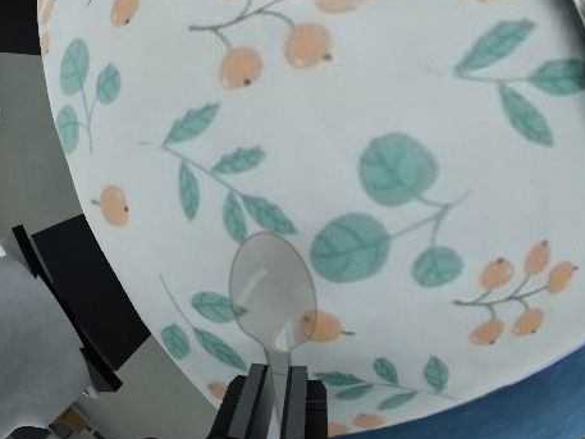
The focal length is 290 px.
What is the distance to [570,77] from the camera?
73 millimetres

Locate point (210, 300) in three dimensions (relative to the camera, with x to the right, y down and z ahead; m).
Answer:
(-0.042, 0.042, 0.144)

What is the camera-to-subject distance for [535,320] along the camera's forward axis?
0.109 m

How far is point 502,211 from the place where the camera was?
0.099 metres

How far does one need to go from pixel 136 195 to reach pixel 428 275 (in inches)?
5.67

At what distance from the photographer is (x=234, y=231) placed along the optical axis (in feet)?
0.418

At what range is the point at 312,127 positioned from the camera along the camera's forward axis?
107 millimetres

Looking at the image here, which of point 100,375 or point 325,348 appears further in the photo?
point 100,375

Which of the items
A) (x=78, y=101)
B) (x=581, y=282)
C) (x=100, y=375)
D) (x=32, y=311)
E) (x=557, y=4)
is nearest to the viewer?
(x=557, y=4)

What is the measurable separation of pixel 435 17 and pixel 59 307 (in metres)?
0.317

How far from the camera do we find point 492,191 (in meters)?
0.098

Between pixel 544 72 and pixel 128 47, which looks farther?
pixel 128 47

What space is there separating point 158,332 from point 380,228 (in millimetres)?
148

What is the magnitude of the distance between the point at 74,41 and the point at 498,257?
0.254 metres

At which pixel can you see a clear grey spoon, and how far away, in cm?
[274, 300], 9.6 cm

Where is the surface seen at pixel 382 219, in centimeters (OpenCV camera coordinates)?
(3.5, 0.0, 11.2)

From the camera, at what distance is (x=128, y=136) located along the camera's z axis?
0.127 m

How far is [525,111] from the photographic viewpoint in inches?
3.32
